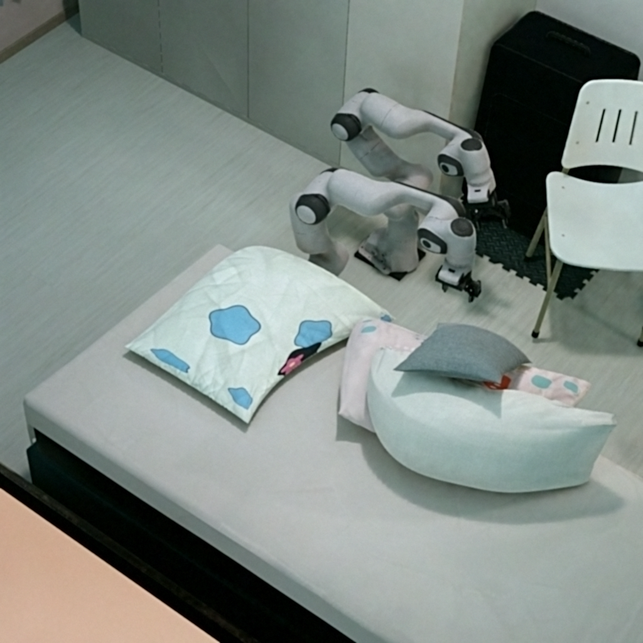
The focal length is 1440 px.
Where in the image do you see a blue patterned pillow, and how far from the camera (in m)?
(259, 288), 4.334 m

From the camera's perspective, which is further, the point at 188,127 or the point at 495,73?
the point at 188,127

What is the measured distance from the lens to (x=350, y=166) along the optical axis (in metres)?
5.53

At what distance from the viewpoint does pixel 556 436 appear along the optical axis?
3.86 metres

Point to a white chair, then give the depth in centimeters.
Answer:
[594, 211], 487.5 centimeters

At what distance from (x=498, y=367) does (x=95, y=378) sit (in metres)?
1.19

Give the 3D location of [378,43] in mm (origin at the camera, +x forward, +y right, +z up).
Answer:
(5041, 199, 974)

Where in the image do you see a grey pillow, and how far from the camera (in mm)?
[443,354], 3893 mm

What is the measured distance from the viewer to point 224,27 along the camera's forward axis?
216.45 inches

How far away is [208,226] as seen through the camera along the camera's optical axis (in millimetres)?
5349

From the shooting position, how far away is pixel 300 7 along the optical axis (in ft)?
16.99

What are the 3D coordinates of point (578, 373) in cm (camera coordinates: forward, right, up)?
(492.6, 87.9, -17.9)

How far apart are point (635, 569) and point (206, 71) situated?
2.81 m

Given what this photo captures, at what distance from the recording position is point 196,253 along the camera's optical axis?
206.73 inches

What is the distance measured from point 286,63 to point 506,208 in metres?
1.16

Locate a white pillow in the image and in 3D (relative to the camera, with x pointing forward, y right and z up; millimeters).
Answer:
(473, 428), at (3854, 405, -286)

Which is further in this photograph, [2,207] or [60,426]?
[2,207]

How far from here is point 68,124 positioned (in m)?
5.72

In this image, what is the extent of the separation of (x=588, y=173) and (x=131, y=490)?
6.587 ft

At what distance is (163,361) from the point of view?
4224 millimetres
